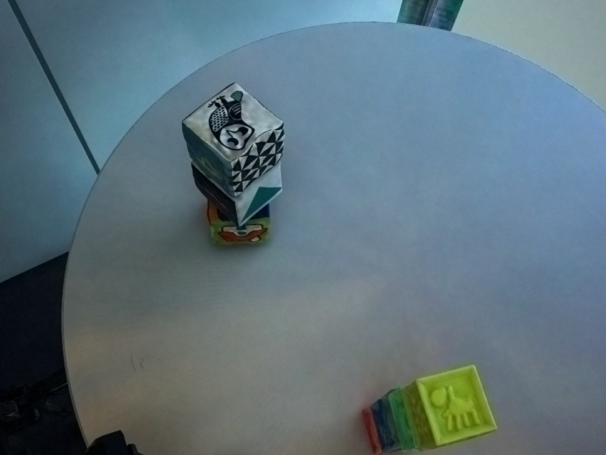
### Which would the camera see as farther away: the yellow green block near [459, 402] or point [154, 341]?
point [154, 341]

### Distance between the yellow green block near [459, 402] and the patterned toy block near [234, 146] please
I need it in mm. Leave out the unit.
322

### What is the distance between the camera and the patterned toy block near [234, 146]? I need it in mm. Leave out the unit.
597

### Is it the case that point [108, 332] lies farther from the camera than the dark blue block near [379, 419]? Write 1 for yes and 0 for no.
1

